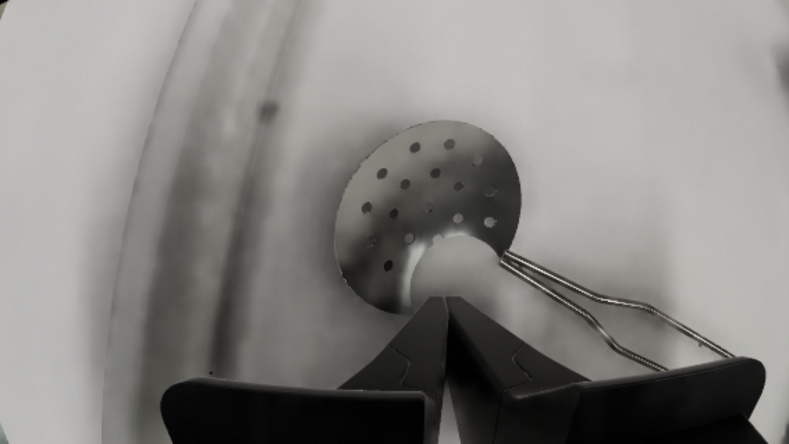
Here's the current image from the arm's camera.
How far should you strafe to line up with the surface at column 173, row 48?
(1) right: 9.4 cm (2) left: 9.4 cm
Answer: 2
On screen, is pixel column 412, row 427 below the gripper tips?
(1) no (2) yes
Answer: 2
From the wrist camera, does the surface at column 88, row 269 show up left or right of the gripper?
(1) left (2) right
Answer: 1
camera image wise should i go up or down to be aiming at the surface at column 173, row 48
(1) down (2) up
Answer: 2
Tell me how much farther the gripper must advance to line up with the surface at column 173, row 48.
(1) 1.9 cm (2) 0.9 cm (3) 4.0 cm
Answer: 3
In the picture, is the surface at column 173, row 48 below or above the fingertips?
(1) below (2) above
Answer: 2
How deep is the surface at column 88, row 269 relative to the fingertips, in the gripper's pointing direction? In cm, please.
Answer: 1.0 cm
